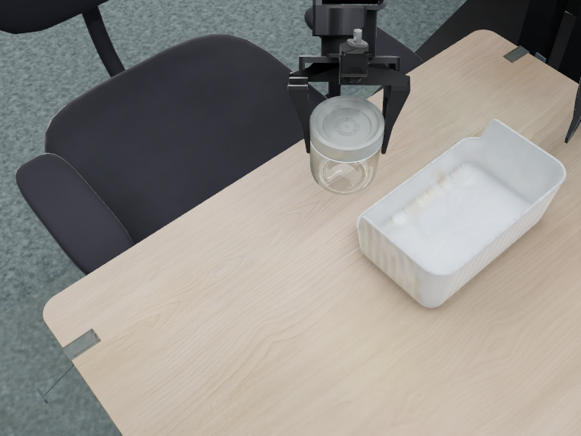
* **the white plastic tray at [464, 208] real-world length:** 9.7 inches
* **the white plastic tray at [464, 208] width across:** 5.8 inches
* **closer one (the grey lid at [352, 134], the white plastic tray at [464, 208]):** the grey lid
